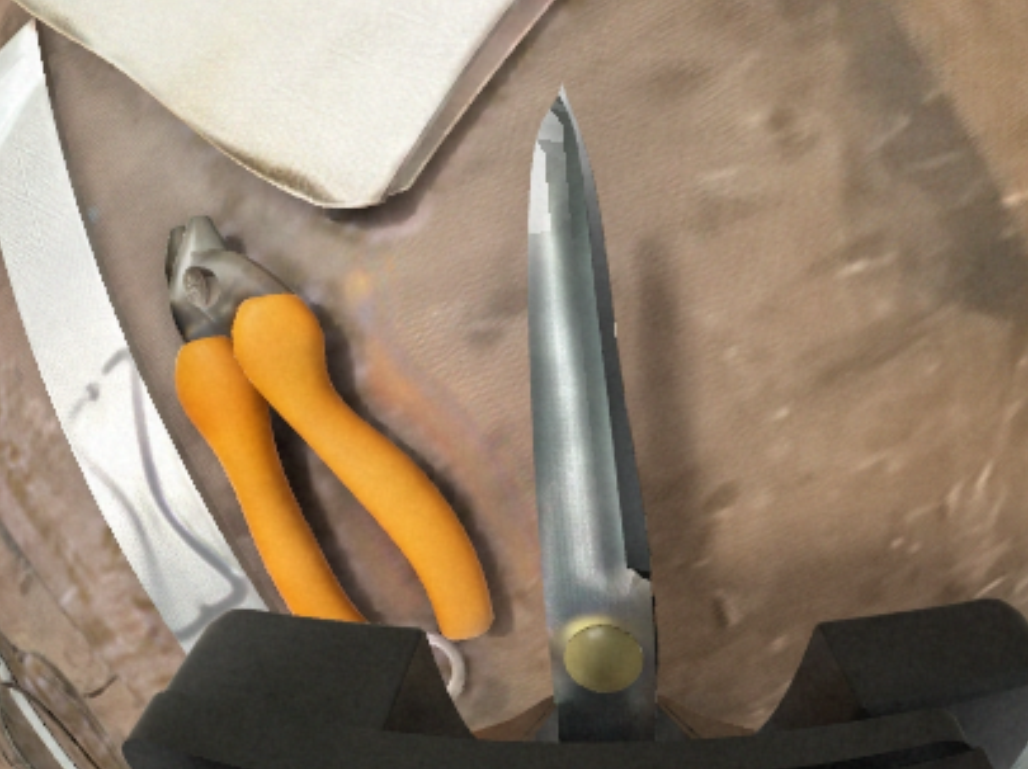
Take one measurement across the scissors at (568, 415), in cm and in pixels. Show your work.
Actual size ≈ 1.9 cm
Edges: (533, 419), (626, 410)
Apparent size = √((626 - 533)² + (419 - 410)²) = 93 px
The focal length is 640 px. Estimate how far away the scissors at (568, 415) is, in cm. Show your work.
Depth = focal length · actual size / apparent size = 640 · 1.9 / 93 = 13.1 cm
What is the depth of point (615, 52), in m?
0.180
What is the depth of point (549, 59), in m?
0.179
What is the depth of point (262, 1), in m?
0.154
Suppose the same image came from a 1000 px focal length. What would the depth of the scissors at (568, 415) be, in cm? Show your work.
Depth = focal length · actual size / apparent size = 1000 · 1.9 / 93 = 20.4 cm
